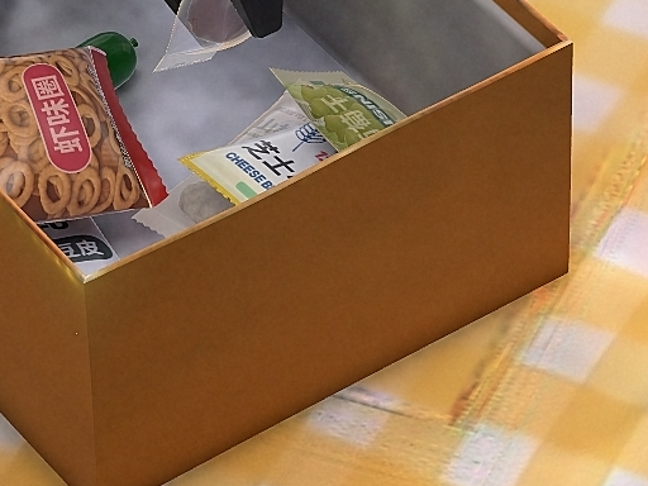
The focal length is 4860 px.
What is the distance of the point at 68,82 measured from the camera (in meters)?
1.76

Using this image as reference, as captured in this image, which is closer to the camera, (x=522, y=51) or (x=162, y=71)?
(x=522, y=51)

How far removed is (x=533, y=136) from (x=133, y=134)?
0.16m

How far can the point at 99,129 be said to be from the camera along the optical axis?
5.744 ft

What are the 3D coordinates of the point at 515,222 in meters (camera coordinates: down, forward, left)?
(-0.007, 1.730, -0.068)

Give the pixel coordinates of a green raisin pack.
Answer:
(338, 98)

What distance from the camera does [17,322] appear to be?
1.67 metres

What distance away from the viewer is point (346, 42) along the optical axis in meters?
1.83

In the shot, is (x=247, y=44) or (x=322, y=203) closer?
(x=322, y=203)

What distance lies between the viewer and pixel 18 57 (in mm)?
1763

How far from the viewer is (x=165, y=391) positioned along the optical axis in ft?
5.46

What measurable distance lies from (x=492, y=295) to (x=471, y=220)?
0.04 metres

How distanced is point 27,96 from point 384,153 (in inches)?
6.09

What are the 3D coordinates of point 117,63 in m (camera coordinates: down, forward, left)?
(-0.067, 1.824, 0.078)

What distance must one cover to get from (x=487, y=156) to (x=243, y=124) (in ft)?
0.50

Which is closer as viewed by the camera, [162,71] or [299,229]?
[299,229]

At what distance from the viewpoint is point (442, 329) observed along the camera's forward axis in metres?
1.74

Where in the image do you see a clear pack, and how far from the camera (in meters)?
(211, 6), 1.753 meters

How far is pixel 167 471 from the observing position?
1.69m
